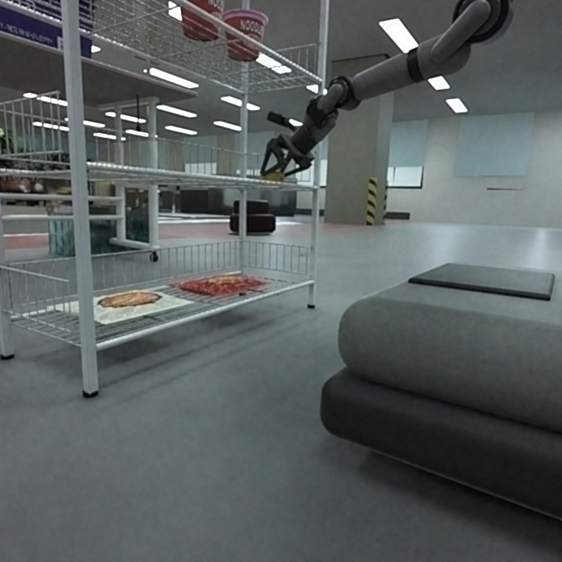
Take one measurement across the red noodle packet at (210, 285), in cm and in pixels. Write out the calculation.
Physical size ≈ 22.2 cm
Opposite edges: (180, 288), (266, 281)
Size in pixels = √((266 - 180)² + (288 - 281)²) = 86 px
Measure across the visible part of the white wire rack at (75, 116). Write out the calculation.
Physical size ≈ 55.3 cm
Opposite edges: (164, 5), (164, 330)
Size in pixels = 330 - 5 = 325 px
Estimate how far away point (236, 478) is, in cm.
43.8
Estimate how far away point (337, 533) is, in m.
0.369
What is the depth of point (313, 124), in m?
0.947
